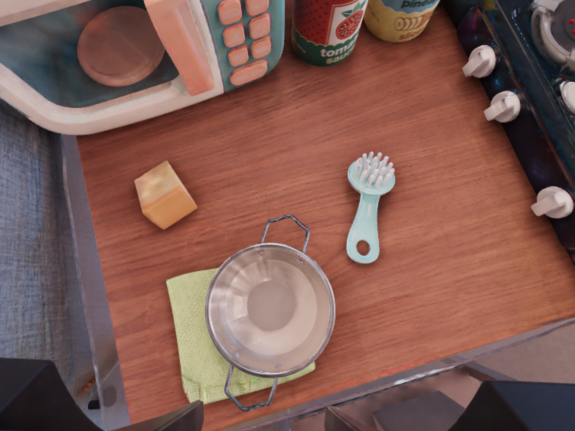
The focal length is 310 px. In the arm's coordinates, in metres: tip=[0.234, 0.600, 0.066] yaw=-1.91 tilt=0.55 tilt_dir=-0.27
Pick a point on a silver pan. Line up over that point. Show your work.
Silver pan: pixel (259, 295)
Going straight down, the gripper lands at: (272, 356)
Error right in the picture ≈ -0.013 m
Error up in the picture ≈ 0.046 m
Picture right, in the arm's axes = (cos(yaw), sin(yaw)) = (cos(-1.91), sin(-1.91)) = (-0.333, -0.943)
Picture up, in the arm's axes = (-sin(yaw), cos(yaw)) = (0.943, -0.333)
Move = error right × picture right + error up × picture up = -0.013 × (-0.333, -0.943) + 0.046 × (0.943, -0.333) = (0.048, -0.003) m
New position = tip + move = (0.234, 0.600) + (0.048, -0.003) = (0.282, 0.597) m
Distance to move = √(0.048² + (-0.003)²) = 0.048 m
Lined up before the move (within 0.02 m)? 0.048 ≥ 0.02, so no
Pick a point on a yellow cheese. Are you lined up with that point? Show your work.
Yellow cheese: pixel (163, 181)
Going straight down, the gripper lands at: (272, 356)
Error right in the picture ≈ -0.103 m
Error up in the picture ≈ 0.142 m
Picture right, in the arm's axes = (cos(yaw), sin(yaw)) = (cos(-1.91), sin(-1.91)) = (-0.333, -0.943)
Picture up, in the arm's axes = (-sin(yaw), cos(yaw)) = (0.943, -0.333)
Move = error right × picture right + error up × picture up = -0.103 × (-0.333, -0.943) + 0.142 × (0.943, -0.333) = (0.168, 0.050) m
New position = tip + move = (0.234, 0.600) + (0.168, 0.050) = (0.402, 0.650) m
Distance to move = √(0.168² + 0.050²) = 0.175 m
Lined up (within 0.02 m)? 0.175 ≥ 0.02, so no
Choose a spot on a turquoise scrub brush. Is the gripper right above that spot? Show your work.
Turquoise scrub brush: pixel (361, 172)
Going straight down, the gripper lands at: (272, 356)
Error right in the picture ≈ 0.072 m
Error up in the picture ≈ 0.156 m
Picture right, in the arm's axes = (cos(yaw), sin(yaw)) = (cos(-1.91), sin(-1.91)) = (-0.333, -0.943)
Picture up, in the arm's axes = (-sin(yaw), cos(yaw)) = (0.943, -0.333)
Move = error right × picture right + error up × picture up = 0.072 × (-0.333, -0.943) + 0.156 × (0.943, -0.333) = (0.123, -0.120) m
New position = tip + move = (0.234, 0.600) + (0.123, -0.120) = (0.357, 0.480) m
Distance to move = √(0.123² + (-0.120)²) = 0.172 m
Lined up (within 0.02 m)? 0.172 ≥ 0.02, so no
